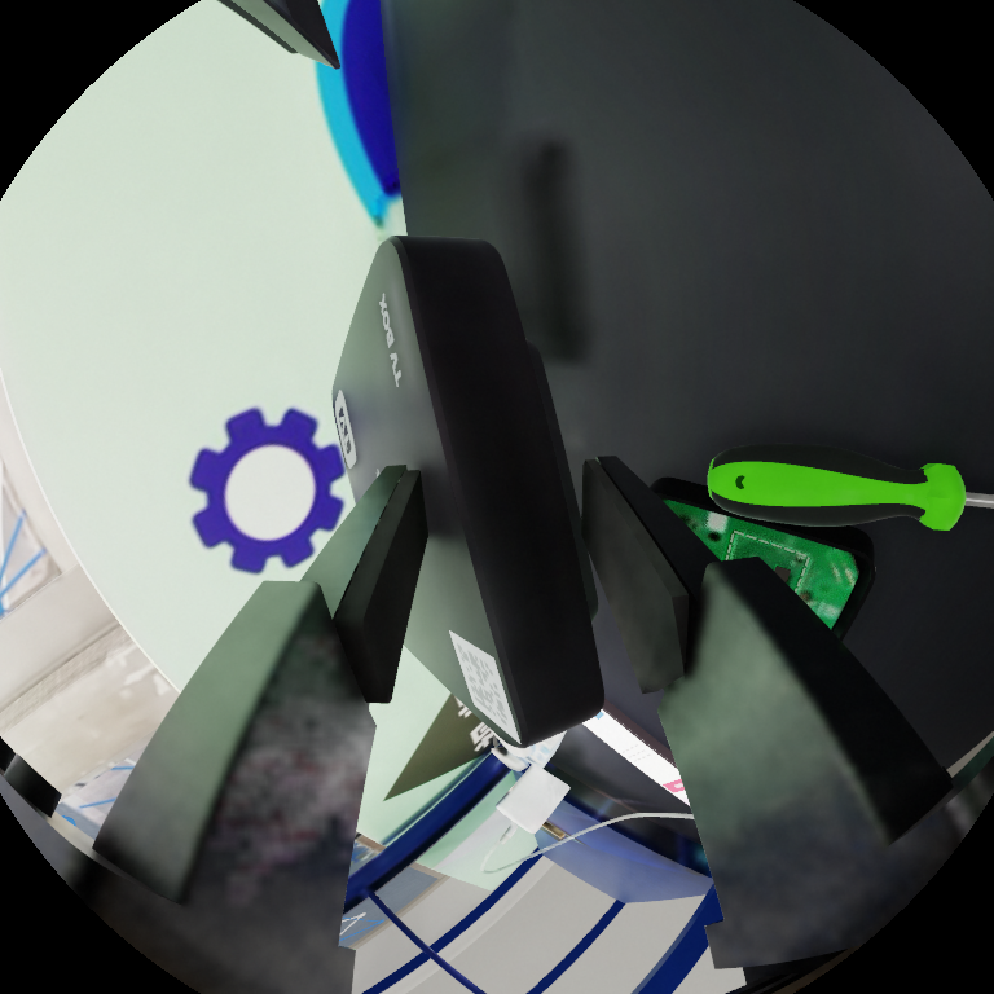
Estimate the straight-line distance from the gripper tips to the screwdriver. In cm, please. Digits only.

10.3

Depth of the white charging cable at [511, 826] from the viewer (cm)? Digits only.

33.3

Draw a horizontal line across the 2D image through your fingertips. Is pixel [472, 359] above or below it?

above

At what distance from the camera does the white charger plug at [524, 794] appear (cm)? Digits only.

35.4

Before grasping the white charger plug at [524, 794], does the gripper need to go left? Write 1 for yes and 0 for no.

0

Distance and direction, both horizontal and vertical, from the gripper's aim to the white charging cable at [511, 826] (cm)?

right: 1.7, then down: 43.5

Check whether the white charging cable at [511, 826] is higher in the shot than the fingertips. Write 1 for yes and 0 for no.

0

